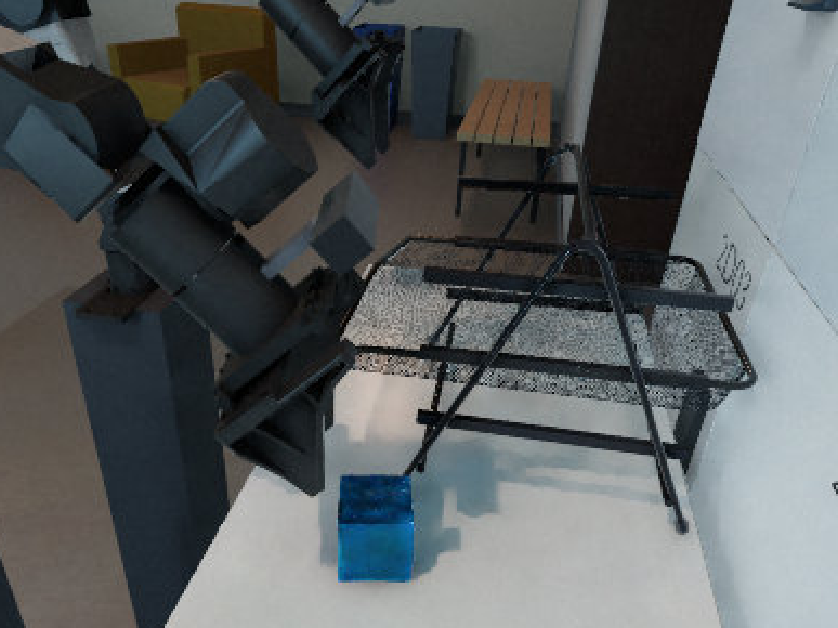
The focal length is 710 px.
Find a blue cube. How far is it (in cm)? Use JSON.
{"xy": [362, 538], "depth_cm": 52.8}
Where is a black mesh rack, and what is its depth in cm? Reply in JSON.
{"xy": [639, 297], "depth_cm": 51.2}
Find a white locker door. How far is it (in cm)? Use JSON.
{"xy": [784, 89], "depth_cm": 61.3}
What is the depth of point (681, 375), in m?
0.541
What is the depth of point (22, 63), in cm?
38.9
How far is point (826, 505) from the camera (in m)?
0.445
